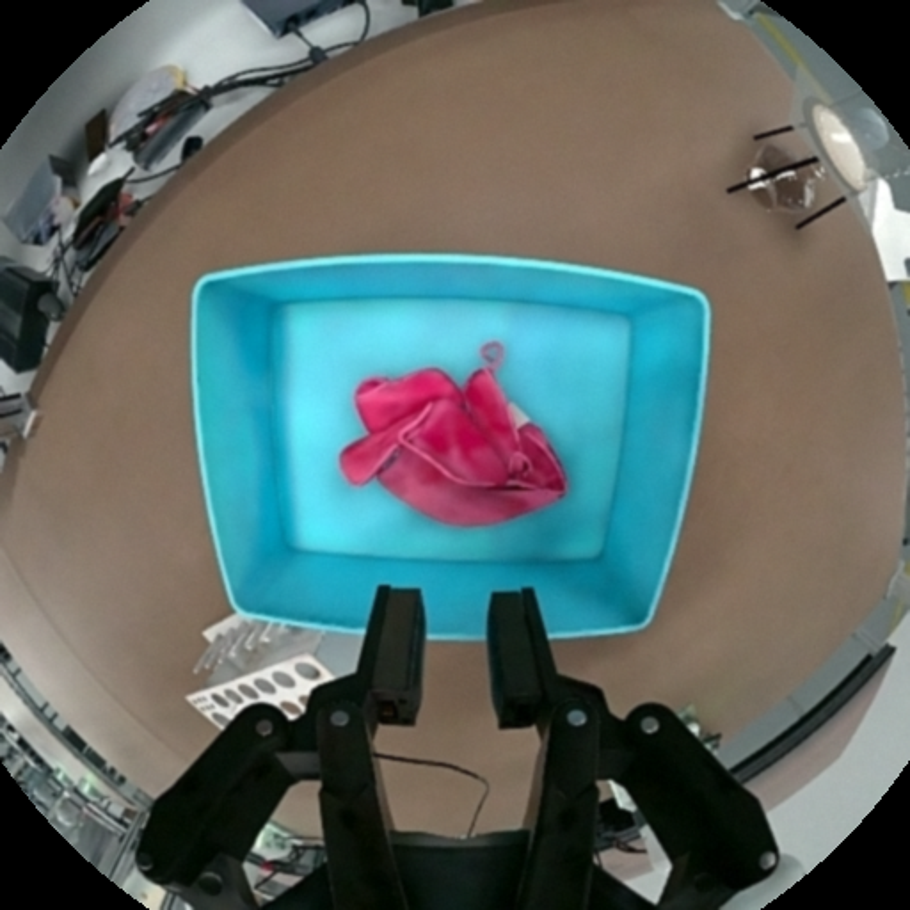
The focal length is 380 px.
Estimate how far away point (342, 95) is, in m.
0.219
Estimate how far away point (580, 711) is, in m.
0.073
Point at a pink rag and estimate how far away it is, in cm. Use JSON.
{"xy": [461, 470], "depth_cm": 27.9}
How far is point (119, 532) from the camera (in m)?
0.333
